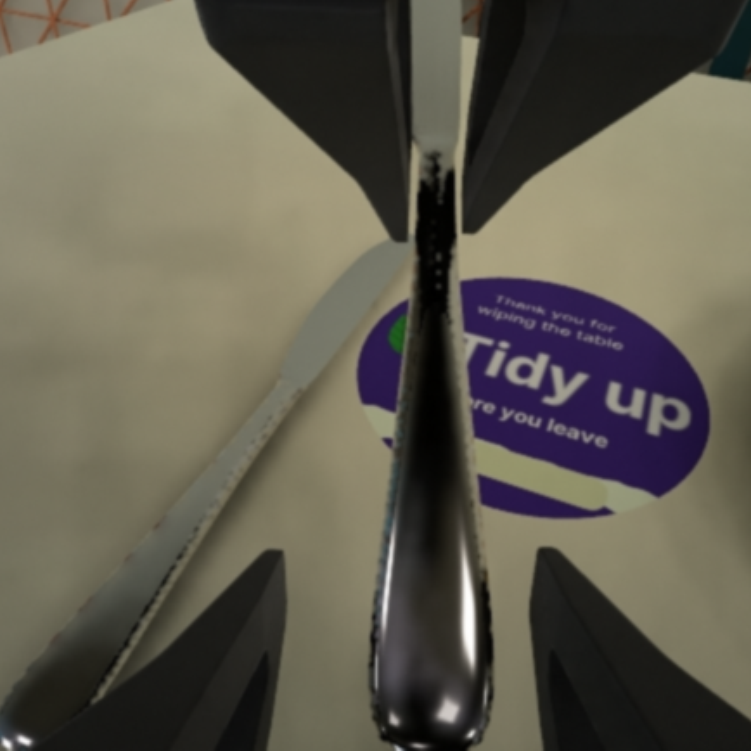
Hey, is point (296, 359) within 0.08 meters of your fingertips right now?

No

How far in the gripper's pointing direction does point (134, 289) lie beyond the fingertips?

Around 0.166 meters

What's the left-right separation from the fingertips to point (134, 289)?

Left 0.109 meters

